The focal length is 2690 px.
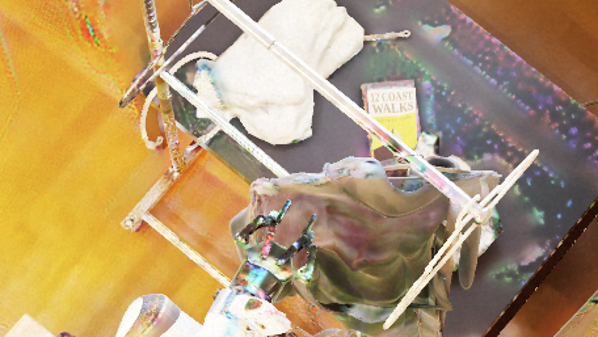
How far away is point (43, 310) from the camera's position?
590.6cm

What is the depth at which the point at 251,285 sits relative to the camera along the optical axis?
4.214m

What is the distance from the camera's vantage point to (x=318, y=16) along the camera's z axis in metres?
5.544

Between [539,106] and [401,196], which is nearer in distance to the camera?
[401,196]

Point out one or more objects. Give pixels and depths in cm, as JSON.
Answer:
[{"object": "dark clothes hanger", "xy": [131, 95], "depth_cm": 452.5}, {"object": "metal clothes rack", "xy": [151, 199], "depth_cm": 583.7}]

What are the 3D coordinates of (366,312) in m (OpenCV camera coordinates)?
(0.126, 0.268, 5.012)

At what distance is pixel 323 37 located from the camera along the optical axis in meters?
5.535

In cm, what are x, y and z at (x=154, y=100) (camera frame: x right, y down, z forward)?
(-29.9, -14.1, 555.0)

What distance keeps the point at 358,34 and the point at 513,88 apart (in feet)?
1.107

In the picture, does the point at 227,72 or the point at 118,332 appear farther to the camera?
the point at 227,72

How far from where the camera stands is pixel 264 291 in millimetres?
4216

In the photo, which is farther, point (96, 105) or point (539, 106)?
point (96, 105)

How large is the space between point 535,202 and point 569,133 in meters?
0.164

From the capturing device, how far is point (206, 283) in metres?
5.917

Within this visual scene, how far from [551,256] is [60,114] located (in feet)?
3.785

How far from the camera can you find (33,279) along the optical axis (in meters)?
5.923

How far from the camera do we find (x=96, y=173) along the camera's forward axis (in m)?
5.981

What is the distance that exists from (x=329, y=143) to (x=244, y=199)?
1.610 feet
